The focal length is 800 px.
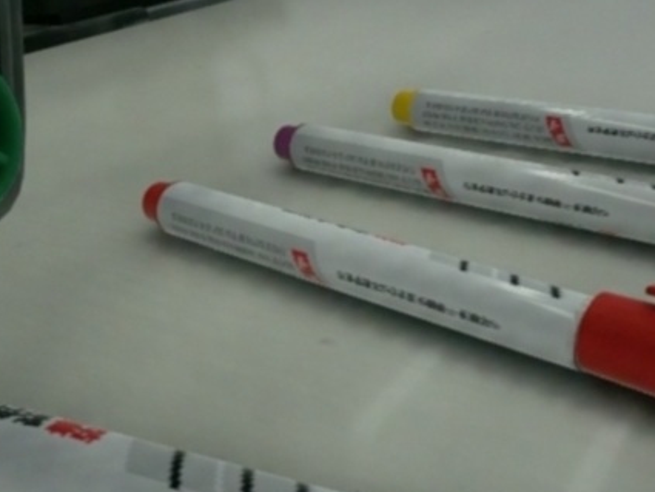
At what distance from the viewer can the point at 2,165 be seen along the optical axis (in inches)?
2.47

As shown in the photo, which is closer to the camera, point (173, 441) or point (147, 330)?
point (173, 441)

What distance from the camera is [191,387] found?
0.383 ft

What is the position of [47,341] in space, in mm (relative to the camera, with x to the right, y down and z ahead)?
(-46, 16, 134)

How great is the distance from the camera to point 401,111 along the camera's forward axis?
211mm

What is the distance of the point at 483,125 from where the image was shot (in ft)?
0.633

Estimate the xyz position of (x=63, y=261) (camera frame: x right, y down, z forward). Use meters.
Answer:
(-0.053, 0.003, 0.163)

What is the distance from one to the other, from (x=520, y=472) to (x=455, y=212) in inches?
3.02

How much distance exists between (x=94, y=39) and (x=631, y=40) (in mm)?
273

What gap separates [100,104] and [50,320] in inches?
6.28

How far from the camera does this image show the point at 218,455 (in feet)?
0.336

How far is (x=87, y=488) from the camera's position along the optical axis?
0.282ft

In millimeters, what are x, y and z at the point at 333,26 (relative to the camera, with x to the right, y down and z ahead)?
(3, -104, 374)

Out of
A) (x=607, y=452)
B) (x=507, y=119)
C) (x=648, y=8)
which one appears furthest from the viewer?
(x=648, y=8)

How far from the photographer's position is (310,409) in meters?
0.108

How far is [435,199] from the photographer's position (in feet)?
0.552

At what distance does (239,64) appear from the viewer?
320 millimetres

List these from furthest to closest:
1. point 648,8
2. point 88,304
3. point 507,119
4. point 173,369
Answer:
1. point 648,8
2. point 507,119
3. point 88,304
4. point 173,369

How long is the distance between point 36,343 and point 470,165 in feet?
0.280

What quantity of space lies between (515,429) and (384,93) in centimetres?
17.0

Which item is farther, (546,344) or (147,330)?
(147,330)

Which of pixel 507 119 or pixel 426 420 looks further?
pixel 507 119

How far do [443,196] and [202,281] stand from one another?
5.2 cm
